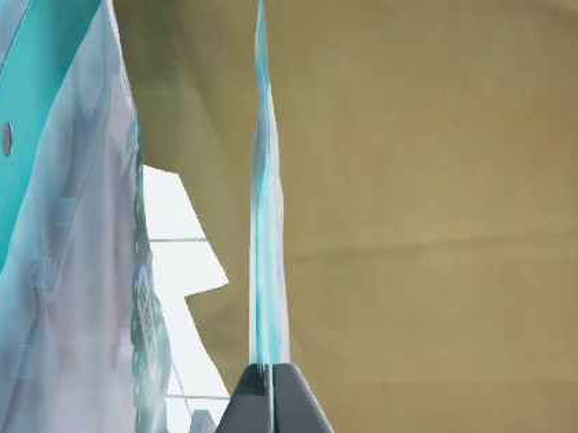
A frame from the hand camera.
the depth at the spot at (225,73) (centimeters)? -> About 32.6 cm
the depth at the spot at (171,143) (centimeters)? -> About 35.4 cm
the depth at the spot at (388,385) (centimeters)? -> About 40.2 cm
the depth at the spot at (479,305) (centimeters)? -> About 35.6 cm
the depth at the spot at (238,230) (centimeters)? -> About 37.2 cm
